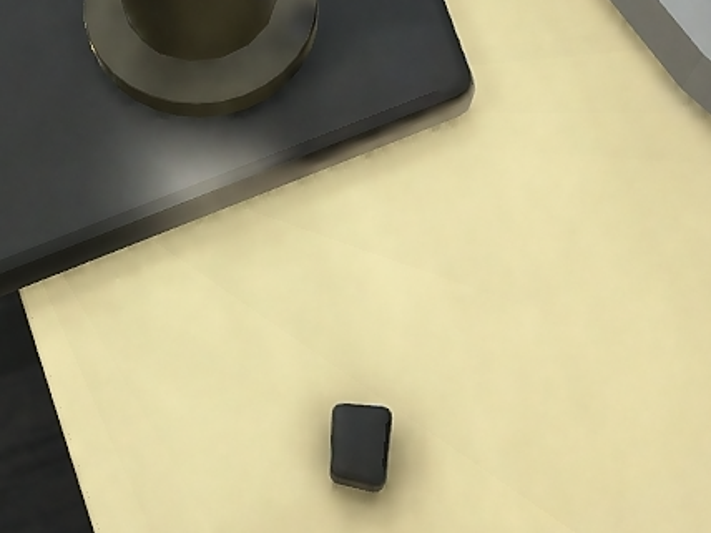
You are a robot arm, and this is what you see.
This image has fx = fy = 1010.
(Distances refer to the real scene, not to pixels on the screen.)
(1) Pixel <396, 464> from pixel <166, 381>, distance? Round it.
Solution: approximately 4 cm
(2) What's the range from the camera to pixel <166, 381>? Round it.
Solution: approximately 15 cm
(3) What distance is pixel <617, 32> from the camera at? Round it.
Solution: approximately 18 cm
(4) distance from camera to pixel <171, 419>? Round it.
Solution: approximately 15 cm
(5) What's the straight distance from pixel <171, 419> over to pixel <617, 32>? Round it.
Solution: approximately 10 cm
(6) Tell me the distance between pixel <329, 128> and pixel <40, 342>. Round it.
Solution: approximately 6 cm
